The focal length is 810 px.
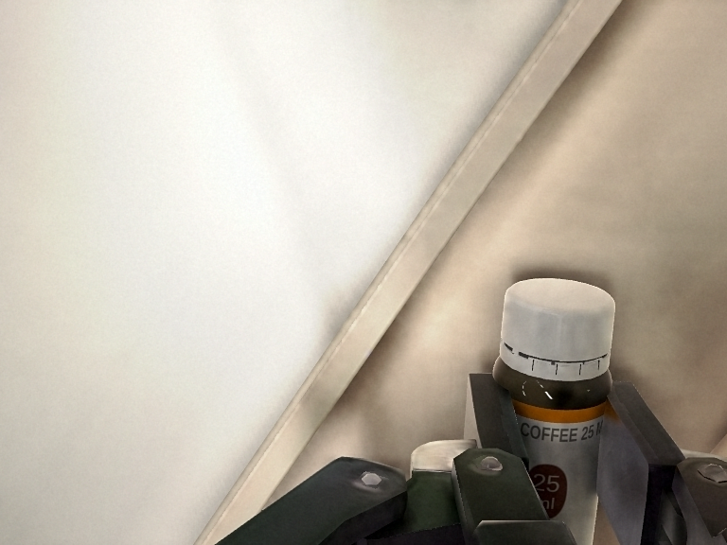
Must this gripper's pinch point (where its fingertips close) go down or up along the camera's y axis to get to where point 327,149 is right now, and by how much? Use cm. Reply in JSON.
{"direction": "up", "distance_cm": 5.8}

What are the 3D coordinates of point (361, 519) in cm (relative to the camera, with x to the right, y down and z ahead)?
(0.0, 3.4, 11.0)

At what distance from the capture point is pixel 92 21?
0.557ft

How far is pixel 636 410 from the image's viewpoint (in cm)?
15.0

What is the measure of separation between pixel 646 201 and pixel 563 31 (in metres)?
0.050

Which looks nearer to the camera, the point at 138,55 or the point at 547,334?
the point at 547,334

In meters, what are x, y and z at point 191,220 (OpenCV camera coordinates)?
(-0.038, -0.011, 0.180)

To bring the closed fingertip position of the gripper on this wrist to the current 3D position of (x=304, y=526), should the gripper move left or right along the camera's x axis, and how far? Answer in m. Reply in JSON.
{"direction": "left", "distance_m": 0.046}

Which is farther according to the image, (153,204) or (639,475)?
(153,204)

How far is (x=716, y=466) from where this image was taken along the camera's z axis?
123 millimetres

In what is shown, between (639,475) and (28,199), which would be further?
(28,199)

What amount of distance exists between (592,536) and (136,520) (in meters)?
0.108

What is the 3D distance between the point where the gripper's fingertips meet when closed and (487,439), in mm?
36

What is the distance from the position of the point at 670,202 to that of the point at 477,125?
1.77 inches

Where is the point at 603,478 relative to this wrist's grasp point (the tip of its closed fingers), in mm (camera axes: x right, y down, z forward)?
(8, 8, -15)

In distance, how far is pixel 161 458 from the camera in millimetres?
195

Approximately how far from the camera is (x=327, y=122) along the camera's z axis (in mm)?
173

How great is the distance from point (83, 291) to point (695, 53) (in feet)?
0.465

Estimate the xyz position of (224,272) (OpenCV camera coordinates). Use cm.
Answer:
(-3.1, 0.0, 18.3)

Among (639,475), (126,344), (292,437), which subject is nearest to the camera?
(639,475)

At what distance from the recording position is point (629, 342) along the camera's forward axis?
0.182 metres

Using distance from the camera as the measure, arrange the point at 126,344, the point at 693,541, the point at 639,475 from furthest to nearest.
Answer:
the point at 126,344, the point at 639,475, the point at 693,541

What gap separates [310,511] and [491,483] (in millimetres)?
27

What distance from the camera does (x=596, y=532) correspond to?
0.637ft

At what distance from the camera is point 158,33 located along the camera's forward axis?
17.0cm

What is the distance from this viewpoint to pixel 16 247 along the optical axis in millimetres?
182
